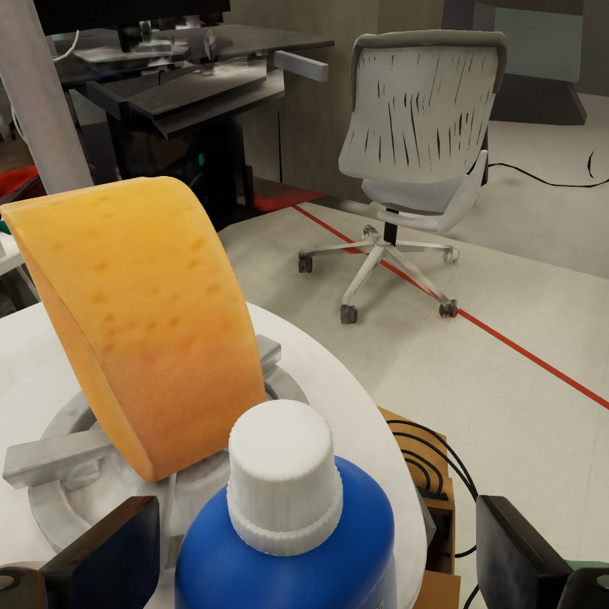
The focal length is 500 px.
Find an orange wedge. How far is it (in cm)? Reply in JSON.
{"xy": [164, 359], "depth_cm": 14.3}
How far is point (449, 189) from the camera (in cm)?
150.1
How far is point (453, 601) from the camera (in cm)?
67.2
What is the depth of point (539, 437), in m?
1.388
